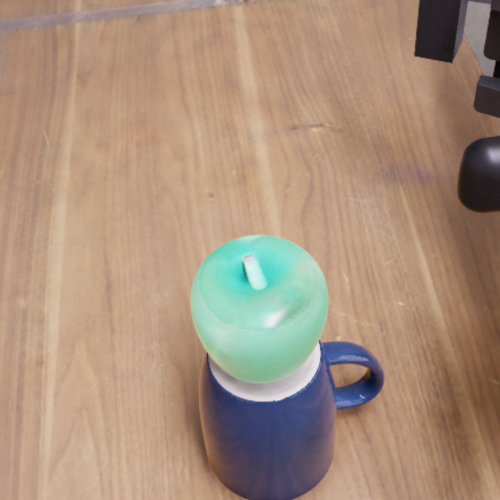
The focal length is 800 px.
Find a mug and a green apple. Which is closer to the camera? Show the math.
Mug: pixel (253, 457), depth ~ 45.1 cm
Green apple: pixel (278, 305), depth ~ 37.5 cm
Depths: 37.5 < 45.1
Answer: green apple
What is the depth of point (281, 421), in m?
0.43
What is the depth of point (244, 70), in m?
0.78
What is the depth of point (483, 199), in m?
0.38
